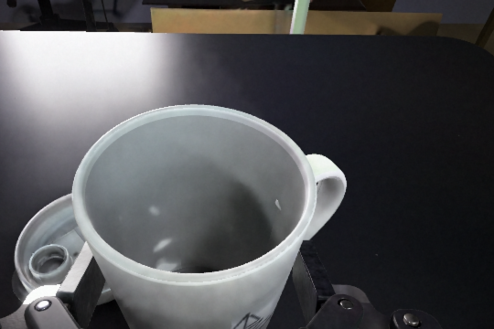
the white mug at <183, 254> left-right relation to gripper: left
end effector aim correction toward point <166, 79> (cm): left: 4.3, then up: 3.8
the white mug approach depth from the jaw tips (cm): 3.7
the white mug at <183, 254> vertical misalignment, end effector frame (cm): down: 3.2
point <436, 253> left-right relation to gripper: right
